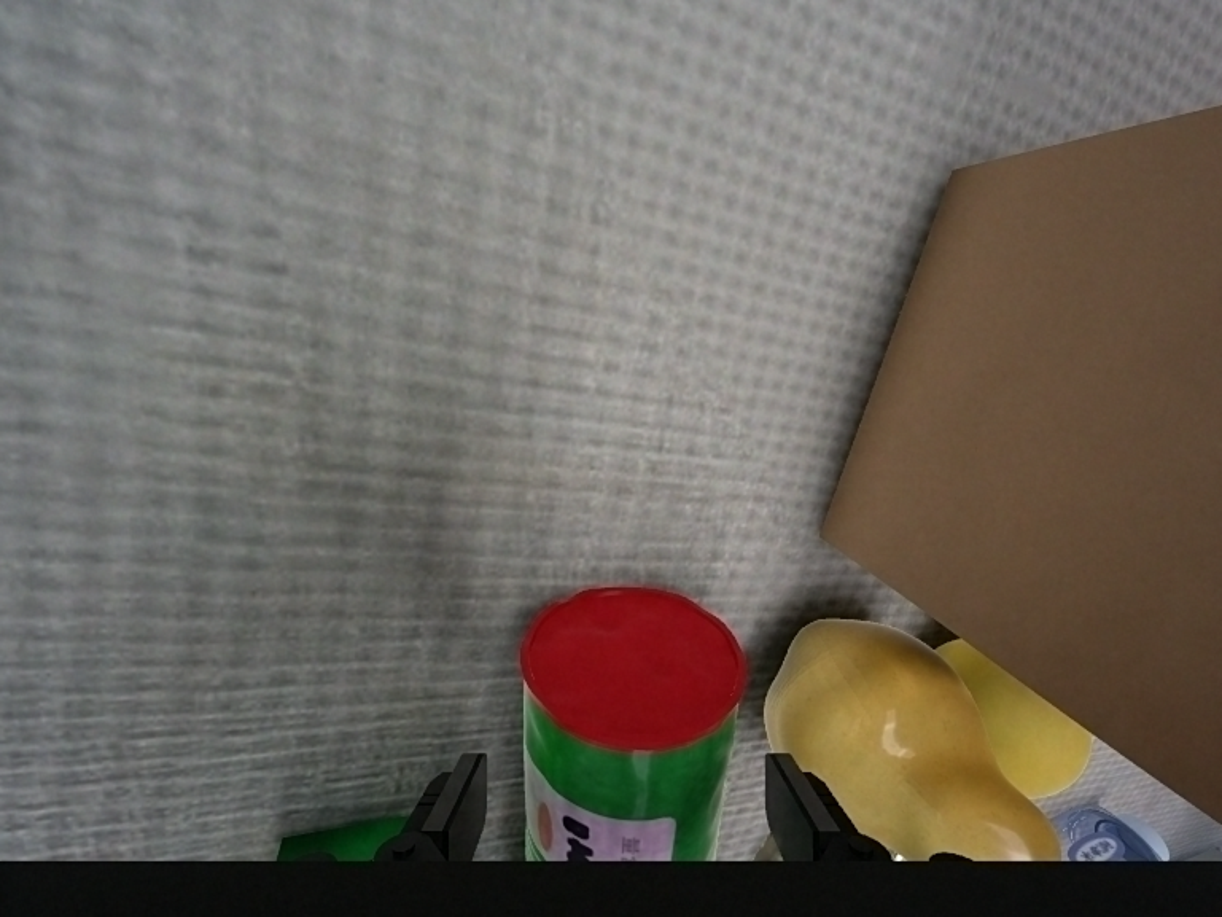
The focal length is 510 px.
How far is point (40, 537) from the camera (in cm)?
12.6
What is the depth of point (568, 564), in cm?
17.6
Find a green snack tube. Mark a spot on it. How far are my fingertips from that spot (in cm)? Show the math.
Where the fingertips would meet: at (625, 771), depth: about 16.2 cm
Green snack tube: at (667, 717), depth: about 13.1 cm
Ahead = object depth - fingertip depth = 13.1 - 16.2 = -3.1 cm
Right of the fingertips: about 1.0 cm
Down from the fingertips: about -3.3 cm
Total distance = sqrt(ahead^2 + right^2 + down^2) = sqrt((-3.1)^2 + 1.0^2 + (-3.3)^2) = 4.6 cm
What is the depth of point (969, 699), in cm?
18.1
